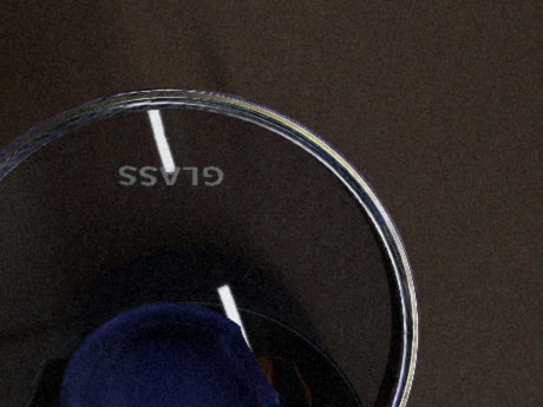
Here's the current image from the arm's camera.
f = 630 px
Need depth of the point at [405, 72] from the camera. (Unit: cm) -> 36.2 cm.
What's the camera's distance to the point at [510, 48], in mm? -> 369 mm.
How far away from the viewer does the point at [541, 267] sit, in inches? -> 16.0 in.
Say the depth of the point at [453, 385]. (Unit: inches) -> 16.4 in.
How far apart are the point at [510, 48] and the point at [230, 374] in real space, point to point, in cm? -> 26.7 cm.
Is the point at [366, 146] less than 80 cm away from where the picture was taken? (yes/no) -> Yes.
